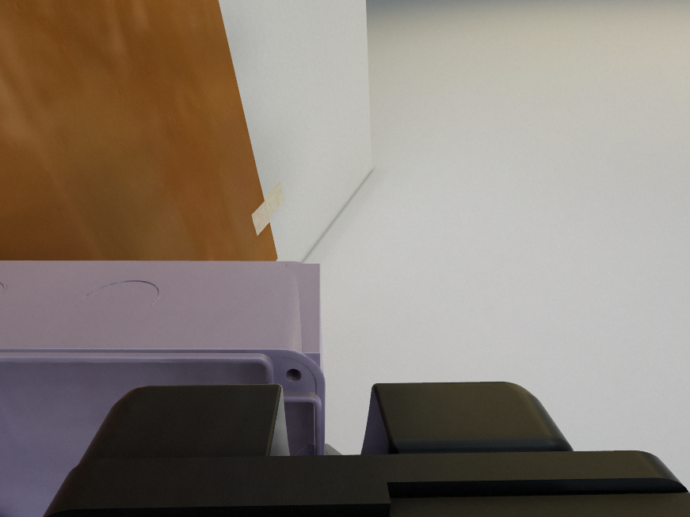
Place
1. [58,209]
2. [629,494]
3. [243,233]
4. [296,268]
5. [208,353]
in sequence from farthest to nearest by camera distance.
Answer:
[243,233], [58,209], [296,268], [208,353], [629,494]

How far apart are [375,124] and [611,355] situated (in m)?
0.531

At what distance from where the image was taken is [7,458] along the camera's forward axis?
0.163 metres

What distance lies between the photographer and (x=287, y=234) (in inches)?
15.91

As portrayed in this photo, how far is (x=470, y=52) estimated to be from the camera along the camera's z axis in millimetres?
1039

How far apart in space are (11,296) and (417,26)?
1500mm

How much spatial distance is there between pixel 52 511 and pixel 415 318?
1.124ft

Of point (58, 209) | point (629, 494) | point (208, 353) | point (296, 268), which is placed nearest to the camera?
point (629, 494)

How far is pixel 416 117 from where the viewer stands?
736 millimetres

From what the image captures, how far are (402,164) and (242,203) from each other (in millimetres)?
336

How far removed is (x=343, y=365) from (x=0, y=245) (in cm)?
23.7

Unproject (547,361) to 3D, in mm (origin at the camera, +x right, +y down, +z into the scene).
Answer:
(151, 77, 321)

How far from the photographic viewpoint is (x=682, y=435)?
272 millimetres

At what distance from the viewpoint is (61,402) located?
0.152 m

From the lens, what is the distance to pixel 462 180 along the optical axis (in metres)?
0.547

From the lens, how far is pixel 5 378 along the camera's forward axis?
5.75 inches

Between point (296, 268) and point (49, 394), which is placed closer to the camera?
point (296, 268)

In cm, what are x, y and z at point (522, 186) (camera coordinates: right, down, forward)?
(21.6, -8.9, 52.3)

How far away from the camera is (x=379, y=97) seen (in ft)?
2.755

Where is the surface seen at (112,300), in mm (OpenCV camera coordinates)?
(-63, 11, 107)

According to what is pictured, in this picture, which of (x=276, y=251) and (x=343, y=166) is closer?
(x=276, y=251)

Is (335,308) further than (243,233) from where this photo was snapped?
Yes

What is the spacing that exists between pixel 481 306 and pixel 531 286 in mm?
54
